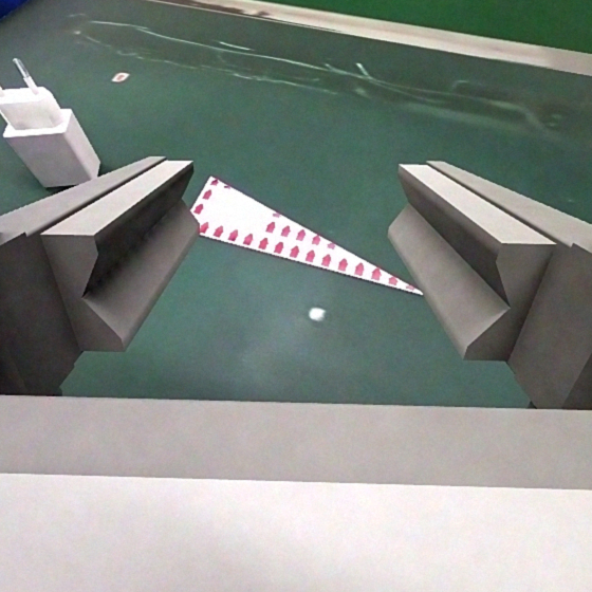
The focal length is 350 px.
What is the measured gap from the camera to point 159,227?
8.3 cm

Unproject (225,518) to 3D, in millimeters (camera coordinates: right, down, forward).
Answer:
(-3, 10, 17)

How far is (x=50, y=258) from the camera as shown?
5.0cm

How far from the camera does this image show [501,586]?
0.015m

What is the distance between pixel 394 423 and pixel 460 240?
2.06 inches

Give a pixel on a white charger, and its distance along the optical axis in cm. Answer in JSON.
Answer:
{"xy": [72, 162], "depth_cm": 23.0}

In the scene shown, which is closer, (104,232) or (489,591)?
(489,591)

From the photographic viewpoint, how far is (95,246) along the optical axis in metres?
0.049

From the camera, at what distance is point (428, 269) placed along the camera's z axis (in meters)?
0.078

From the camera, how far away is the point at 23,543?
0.050 ft

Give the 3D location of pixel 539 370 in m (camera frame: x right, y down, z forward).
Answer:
(0.035, 0.011, 0.053)

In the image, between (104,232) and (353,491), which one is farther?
(104,232)

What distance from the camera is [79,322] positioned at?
2.21 inches

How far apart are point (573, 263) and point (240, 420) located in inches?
1.89

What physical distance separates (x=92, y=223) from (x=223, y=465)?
47 mm

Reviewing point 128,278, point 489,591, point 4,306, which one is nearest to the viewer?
point 489,591

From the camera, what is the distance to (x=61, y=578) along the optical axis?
14mm
